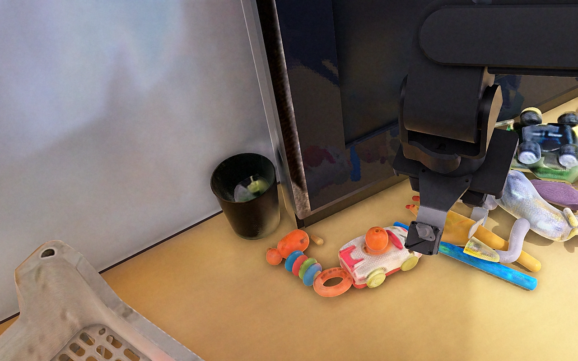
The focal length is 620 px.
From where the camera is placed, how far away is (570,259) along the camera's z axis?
0.72 m

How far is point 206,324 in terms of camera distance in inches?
28.72

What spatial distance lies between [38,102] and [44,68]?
0.124ft

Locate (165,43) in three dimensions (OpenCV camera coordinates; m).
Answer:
(-0.126, -0.141, 0.640)

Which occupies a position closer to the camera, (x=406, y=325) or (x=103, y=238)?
(x=406, y=325)

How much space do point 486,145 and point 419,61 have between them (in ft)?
0.29

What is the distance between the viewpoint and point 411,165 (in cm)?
58.4

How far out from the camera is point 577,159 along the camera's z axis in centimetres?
75.1

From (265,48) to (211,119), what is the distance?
18.1cm

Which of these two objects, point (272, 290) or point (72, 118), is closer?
point (72, 118)

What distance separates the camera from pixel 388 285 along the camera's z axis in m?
0.73

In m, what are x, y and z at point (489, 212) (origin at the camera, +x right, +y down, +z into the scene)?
(0.251, 0.040, 0.781)

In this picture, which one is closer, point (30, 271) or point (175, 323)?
point (30, 271)

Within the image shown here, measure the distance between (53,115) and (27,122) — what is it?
25mm

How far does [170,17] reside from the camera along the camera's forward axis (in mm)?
624

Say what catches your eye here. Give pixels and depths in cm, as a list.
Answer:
- black cup (223, 181): 79.1 cm
- orange ring rattle (286, 248): 75.5 cm
- blue stick (458, 251): 73.3 cm

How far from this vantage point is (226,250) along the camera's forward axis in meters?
0.80

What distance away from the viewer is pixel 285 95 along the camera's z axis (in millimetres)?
622
